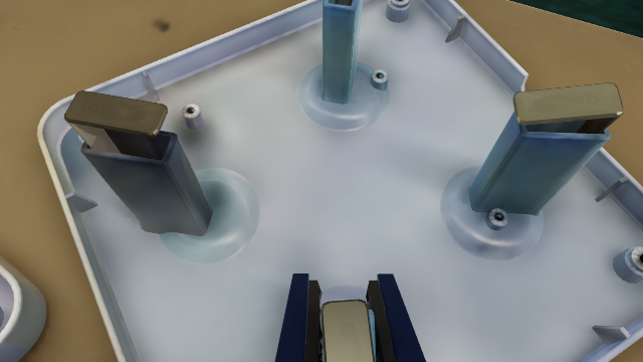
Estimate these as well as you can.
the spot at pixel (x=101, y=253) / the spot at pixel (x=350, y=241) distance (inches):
2.8
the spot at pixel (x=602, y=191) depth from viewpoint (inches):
5.8
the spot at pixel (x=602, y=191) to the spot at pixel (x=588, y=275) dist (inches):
1.1
